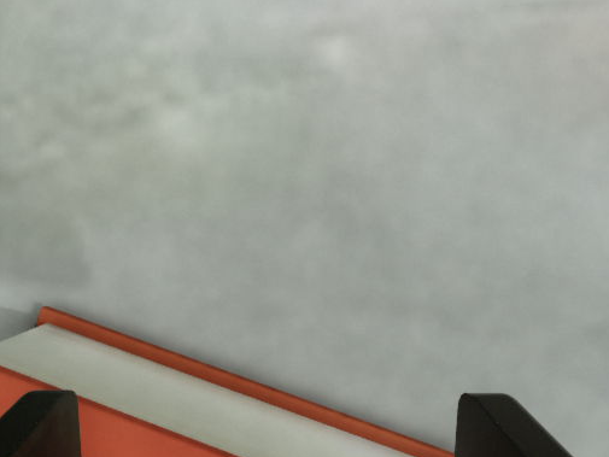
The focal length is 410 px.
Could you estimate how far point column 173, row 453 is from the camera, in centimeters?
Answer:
8.7 centimetres
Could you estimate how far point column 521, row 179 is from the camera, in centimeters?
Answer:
13.0 centimetres
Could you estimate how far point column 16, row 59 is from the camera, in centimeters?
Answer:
13.0 centimetres
